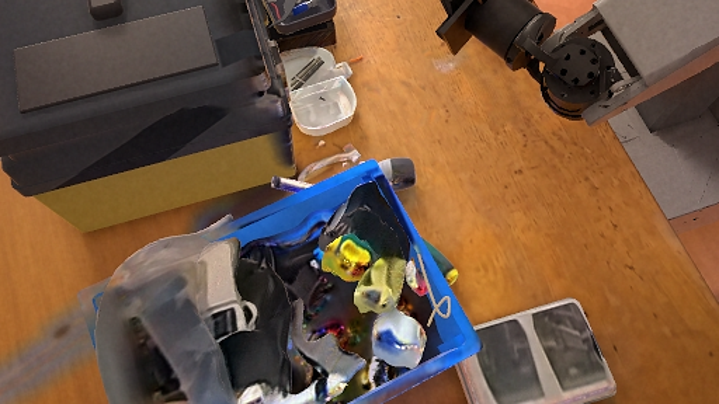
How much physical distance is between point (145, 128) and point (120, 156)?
0.147ft

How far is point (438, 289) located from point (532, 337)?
0.117 m

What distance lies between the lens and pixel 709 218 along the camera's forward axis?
1351 mm

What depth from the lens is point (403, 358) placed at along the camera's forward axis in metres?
0.556

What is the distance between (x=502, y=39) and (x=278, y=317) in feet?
1.116

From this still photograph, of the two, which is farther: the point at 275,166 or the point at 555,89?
the point at 275,166

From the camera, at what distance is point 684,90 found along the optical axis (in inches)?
46.06

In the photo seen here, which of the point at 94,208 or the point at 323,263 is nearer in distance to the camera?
the point at 323,263

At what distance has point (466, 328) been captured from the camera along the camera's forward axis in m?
0.565

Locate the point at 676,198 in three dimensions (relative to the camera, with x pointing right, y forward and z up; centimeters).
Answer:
(63.9, 124.1, 0.7)

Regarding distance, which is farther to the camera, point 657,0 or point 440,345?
point 440,345

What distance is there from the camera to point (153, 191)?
0.653 meters

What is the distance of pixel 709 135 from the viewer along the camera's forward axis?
4.261 feet

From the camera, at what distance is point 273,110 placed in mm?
575

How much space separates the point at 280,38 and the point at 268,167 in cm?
18.4

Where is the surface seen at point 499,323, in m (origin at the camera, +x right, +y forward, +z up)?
(0.141, 0.621, -0.123)

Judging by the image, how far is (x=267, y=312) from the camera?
0.595 metres
